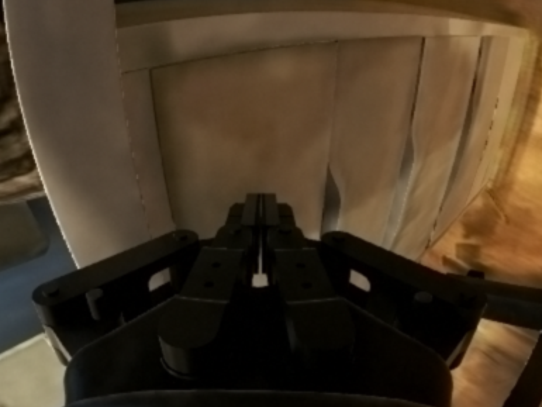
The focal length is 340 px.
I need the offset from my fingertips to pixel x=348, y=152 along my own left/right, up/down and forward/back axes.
Right by 58 millimetres, up by 13 millimetres, forward by 73 millimetres
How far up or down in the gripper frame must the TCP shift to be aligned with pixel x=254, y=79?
Up by 62 millimetres
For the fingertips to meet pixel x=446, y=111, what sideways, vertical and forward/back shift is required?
Right by 192 millimetres, up by 33 millimetres, forward by 172 millimetres
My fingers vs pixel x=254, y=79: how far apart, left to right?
Left by 3 millimetres
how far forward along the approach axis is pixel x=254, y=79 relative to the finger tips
11 millimetres
